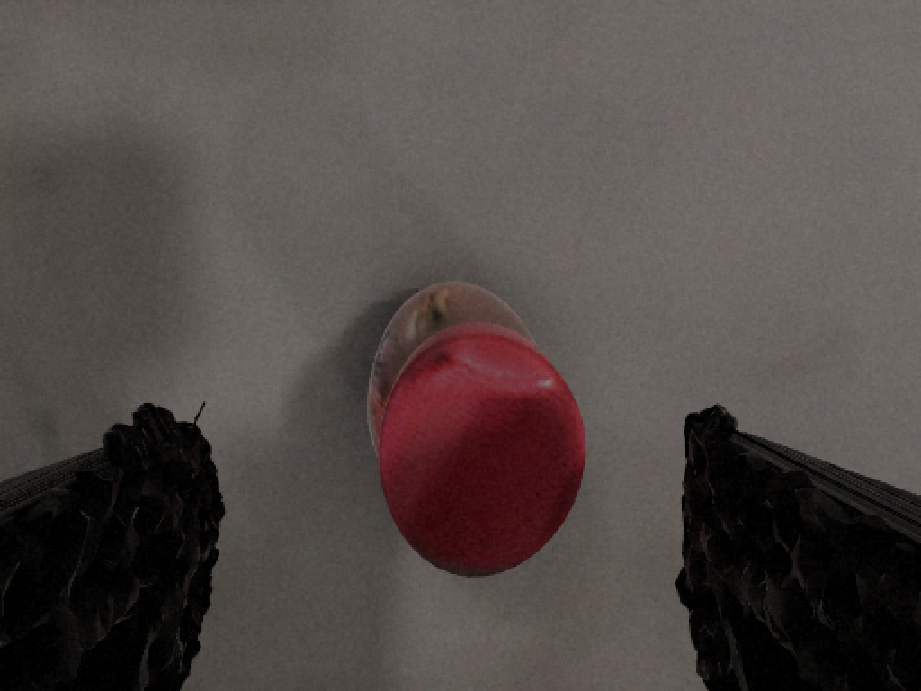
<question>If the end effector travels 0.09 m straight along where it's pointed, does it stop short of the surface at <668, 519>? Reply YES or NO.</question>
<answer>NO.</answer>
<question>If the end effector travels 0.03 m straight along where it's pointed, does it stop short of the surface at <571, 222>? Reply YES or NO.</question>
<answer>YES.</answer>
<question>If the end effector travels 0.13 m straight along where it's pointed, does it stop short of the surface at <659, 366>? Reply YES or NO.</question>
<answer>NO.</answer>
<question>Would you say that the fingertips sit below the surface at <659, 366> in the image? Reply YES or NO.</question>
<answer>YES.</answer>
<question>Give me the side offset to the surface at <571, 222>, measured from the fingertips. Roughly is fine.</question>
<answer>2 cm right.</answer>
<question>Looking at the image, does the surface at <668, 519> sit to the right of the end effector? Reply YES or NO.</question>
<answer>YES.</answer>
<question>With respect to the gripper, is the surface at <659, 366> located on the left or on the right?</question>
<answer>Right.</answer>
